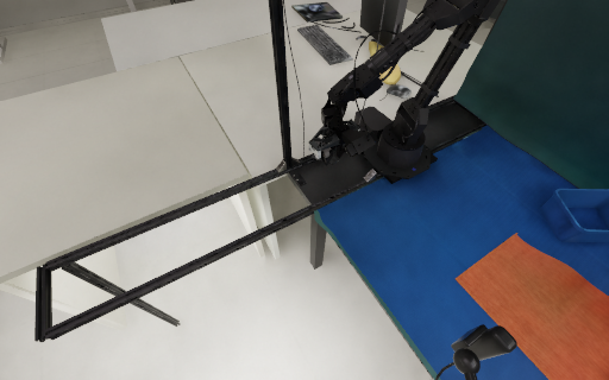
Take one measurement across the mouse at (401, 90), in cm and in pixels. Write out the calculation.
True size ≈ 9.3 cm
Edges: (389, 86), (410, 94)
Size in the image = √((410 - 389)² + (94 - 86)²) = 22 px
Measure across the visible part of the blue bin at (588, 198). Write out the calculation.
True size ≈ 13.9 cm
Edges: (574, 189), (574, 241)
Size in the image = 241 - 189 = 52 px
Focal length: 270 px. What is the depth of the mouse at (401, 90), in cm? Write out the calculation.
Distance from the camera = focal length · true size / size in the image = 270 · 9.3 / 22 = 114.1 cm
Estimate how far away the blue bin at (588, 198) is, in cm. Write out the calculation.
Distance from the camera = focal length · true size / size in the image = 270 · 13.9 / 52 = 72.2 cm
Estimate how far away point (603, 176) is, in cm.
74.1
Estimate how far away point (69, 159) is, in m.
0.91
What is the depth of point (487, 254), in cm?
67.5
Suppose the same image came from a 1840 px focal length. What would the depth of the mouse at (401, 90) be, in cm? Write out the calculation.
Distance from the camera = focal length · true size / size in the image = 1840 · 9.3 / 22 = 777.8 cm
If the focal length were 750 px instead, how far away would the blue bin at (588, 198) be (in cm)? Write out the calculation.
Distance from the camera = focal length · true size / size in the image = 750 · 13.9 / 52 = 200.5 cm
